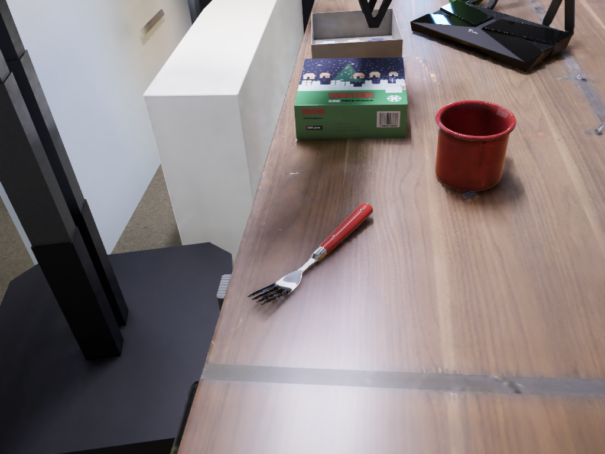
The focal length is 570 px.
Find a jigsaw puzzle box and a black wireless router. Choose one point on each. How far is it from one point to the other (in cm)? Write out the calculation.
Jigsaw puzzle box: pixel (329, 103), depth ≈ 78.3 cm
Black wireless router: pixel (489, 28), depth ≈ 100.2 cm
Offset in the image plane ≈ 34.3 cm
Depth offset = 100.2 − 78.3 = 21.9 cm
Straight-line distance = √(offset in the image plane² + depth offset²) = √(34.3² + 21.9²) = 40.7 cm
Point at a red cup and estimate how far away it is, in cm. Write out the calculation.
Location: (462, 125)
Edges: (475, 100), (475, 190)
Span in the image = 190 − 100 = 90 px
Real span ≈ 11.4 cm
Depth = focal length × real span / span in the image = 570 × 11.4 / 90 = 72.2 cm
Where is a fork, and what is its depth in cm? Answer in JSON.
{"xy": [293, 278], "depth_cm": 59.6}
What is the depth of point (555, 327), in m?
0.527
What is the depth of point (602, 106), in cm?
83.4
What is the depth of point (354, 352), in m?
0.520
